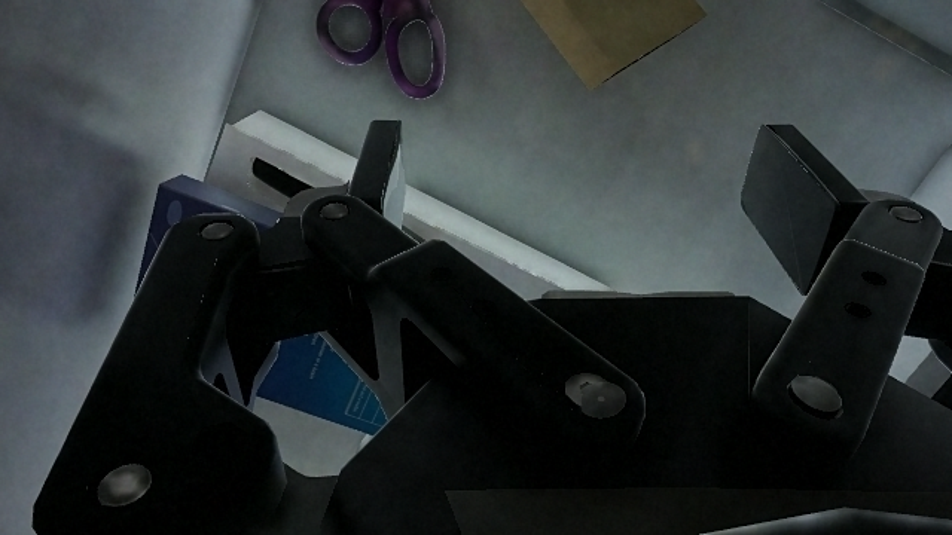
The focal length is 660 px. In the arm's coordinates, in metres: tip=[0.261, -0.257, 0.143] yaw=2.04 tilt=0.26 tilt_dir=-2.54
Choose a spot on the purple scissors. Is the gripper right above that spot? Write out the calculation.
Purple scissors: pixel (412, 12)
Where the gripper would land: (530, 67)
Offset right in the picture ≈ -0.052 m
Offset up in the picture ≈ 0.024 m
Picture right, in the arm's axes = (cos(yaw), sin(yaw)) = (cos(2.04), sin(2.04)) = (-0.452, 0.892)
Picture up, in the arm's axes = (-sin(yaw), cos(yaw)) = (-0.892, -0.452)
Move = offset right * picture right + offset up * picture up = -0.052 * (-0.452, 0.892) + 0.024 * (-0.892, -0.452) = (0.002, -0.057) m
Goal = tip + move = (0.261, -0.257) + (0.002, -0.057) = (0.263, -0.314) m
Distance to move = sqrt(0.002^2 + (-0.057)^2) = 0.057 m
Lined up (within 0.02 m)? 0.057 >= 0.02, so no
